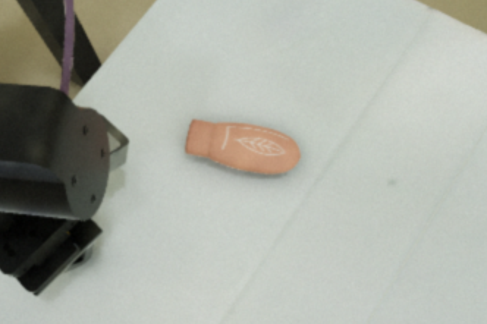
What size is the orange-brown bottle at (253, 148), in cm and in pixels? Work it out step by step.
True size ≈ 10.3 cm
Edge pixels: (188, 135), (300, 158)
Size in pixels = √((300 - 188)² + (158 - 135)²) = 114 px
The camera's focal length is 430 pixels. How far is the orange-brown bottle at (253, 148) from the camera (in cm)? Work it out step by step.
Depth = focal length × true size / size in pixels = 430 × 10.3 / 114 = 38.9 cm
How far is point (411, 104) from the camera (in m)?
0.412
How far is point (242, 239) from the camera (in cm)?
39.1
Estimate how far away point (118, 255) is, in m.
0.396
